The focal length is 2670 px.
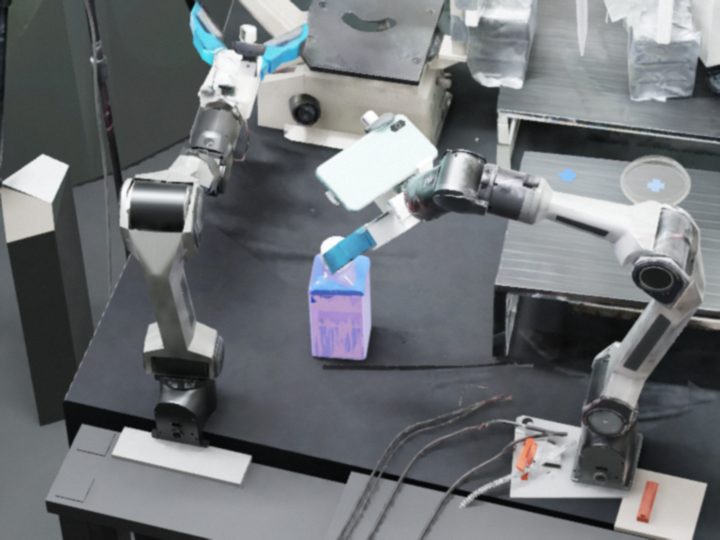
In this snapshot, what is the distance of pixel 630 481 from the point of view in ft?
11.302

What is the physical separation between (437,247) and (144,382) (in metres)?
0.464

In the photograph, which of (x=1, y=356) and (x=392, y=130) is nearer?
(x=392, y=130)

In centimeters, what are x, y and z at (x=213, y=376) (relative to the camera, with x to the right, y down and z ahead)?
(-19.1, 13.8, 347.1)

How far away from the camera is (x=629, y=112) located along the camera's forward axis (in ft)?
12.129

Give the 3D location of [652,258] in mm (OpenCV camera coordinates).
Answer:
(342, -14, 3121)

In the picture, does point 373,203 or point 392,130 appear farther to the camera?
point 373,203

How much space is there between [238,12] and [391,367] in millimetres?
752

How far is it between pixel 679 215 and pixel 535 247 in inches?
15.19

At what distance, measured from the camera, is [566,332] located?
3.631 m

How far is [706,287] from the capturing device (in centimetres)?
347.2

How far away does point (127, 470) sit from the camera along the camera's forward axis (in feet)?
11.598

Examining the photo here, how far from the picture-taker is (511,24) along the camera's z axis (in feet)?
12.042

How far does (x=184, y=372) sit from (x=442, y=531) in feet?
1.290

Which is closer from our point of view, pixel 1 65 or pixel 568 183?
pixel 568 183

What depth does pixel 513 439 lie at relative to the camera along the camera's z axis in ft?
11.509

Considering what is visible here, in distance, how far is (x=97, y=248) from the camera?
187.33 inches
